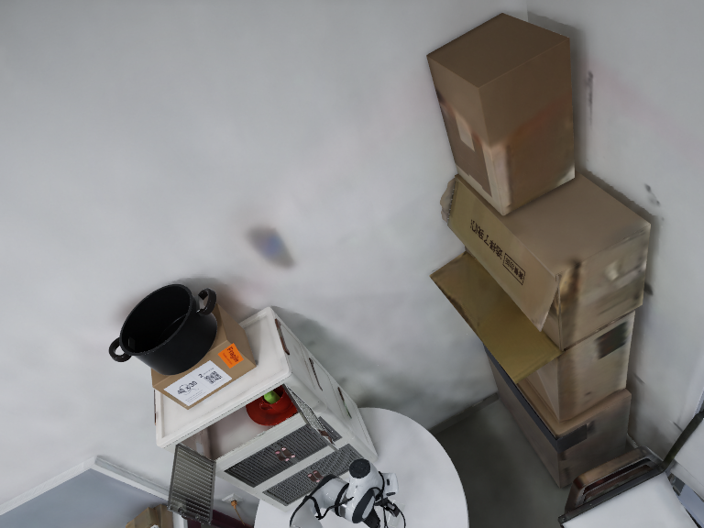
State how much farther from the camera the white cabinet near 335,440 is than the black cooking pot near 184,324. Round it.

48cm

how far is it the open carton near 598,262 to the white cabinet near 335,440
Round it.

111cm

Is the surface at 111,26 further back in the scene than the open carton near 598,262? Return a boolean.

false

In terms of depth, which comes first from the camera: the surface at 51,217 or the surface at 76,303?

the surface at 51,217

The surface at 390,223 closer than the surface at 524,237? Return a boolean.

false

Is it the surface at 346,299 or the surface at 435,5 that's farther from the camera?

the surface at 346,299

